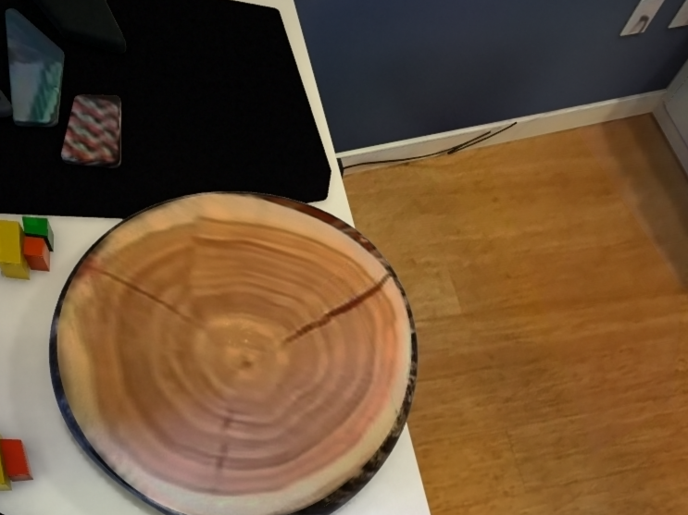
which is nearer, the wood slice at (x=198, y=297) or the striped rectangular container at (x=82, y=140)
The wood slice
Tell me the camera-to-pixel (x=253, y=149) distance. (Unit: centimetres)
Around 91.9 cm
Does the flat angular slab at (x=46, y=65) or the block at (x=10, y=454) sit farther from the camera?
The flat angular slab
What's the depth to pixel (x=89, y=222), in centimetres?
Around 83.9 cm
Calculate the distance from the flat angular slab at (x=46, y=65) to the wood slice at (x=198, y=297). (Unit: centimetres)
Around 42.0 cm
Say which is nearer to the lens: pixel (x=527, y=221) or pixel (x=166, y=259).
Pixel (x=166, y=259)
